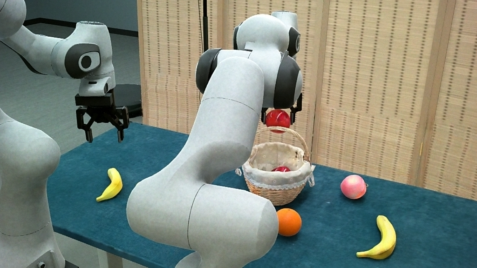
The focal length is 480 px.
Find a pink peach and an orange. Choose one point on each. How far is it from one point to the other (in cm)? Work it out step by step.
Pink peach: at (348, 188), depth ≈ 145.9 cm
Orange: at (291, 220), depth ≈ 127.3 cm
Offset in the image plane ≈ 20.5 cm
Depth offset = 145.9 - 127.3 = 18.6 cm
Straight-line distance = sqrt(offset in the image plane^2 + depth offset^2) = sqrt(20.5^2 + 18.6^2) = 27.7 cm
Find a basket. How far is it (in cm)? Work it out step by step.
Position in the image: (283, 190)
Opposite edges: (261, 128), (292, 200)
Size in pixels = sqrt((292 - 261)^2 + (200 - 128)^2) = 78 px
True size ≈ 23.9 cm
Distance from the camera = focal length * true size / size in pixels = 480 * 23.9 / 78 = 147.1 cm
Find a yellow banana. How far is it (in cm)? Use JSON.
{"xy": [384, 245], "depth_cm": 122.5}
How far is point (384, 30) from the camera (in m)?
1.933
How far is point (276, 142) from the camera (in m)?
1.572
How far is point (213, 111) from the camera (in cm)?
80.8
